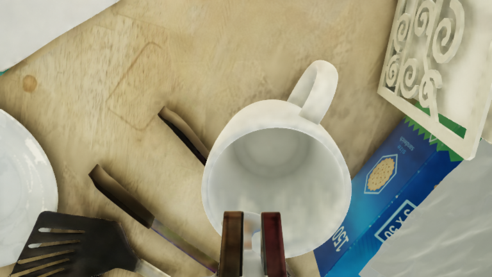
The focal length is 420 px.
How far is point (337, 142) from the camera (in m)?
0.371
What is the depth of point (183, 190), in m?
0.390
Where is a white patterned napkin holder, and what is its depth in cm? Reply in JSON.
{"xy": [470, 149], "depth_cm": 20.9}
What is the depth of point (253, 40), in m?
0.345
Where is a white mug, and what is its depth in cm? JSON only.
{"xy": [291, 149], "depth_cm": 36.8}
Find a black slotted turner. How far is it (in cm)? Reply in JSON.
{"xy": [104, 235], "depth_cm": 39.7}
